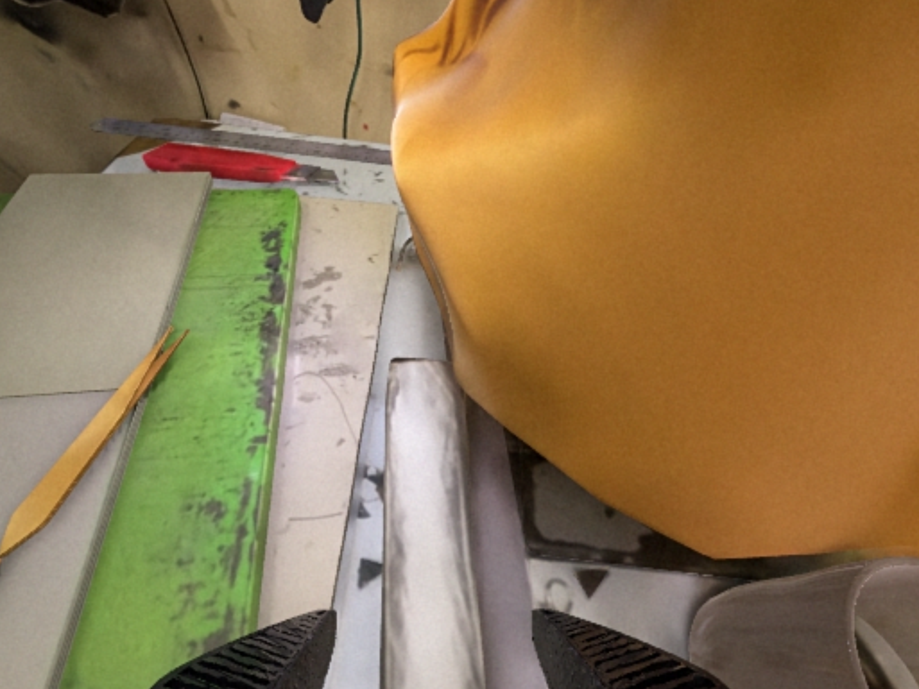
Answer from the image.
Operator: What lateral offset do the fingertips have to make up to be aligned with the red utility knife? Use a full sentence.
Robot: The horizontal offset in the image from the tool tip to the red utility knife is 15.9 centimetres left.
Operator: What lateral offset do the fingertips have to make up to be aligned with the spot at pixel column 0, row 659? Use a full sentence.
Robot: The horizontal offset in the image from the tool tip to the spot at pixel column 0, row 659 is 15.6 centimetres left.
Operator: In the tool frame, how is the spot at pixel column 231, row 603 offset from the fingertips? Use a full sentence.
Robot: In the gripper's own frame, the offset from the fingertips to the spot at pixel column 231, row 603 is 8.1 centimetres left, 1.2 centimetres down and 3.0 centimetres forward.
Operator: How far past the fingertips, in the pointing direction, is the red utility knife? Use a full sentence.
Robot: In the gripper's forward direction, the gap from the tips to the red utility knife measures 19.0 centimetres.
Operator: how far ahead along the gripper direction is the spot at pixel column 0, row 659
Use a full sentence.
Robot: Along where the gripper points, the separation between its tips and the spot at pixel column 0, row 659 is 1.3 centimetres.
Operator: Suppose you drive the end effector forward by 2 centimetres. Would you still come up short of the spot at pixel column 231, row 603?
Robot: yes
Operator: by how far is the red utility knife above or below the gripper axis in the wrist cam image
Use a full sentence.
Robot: The gripper's vertical error to the red utility knife, expressed in its own frame, is 26.7 centimetres up.
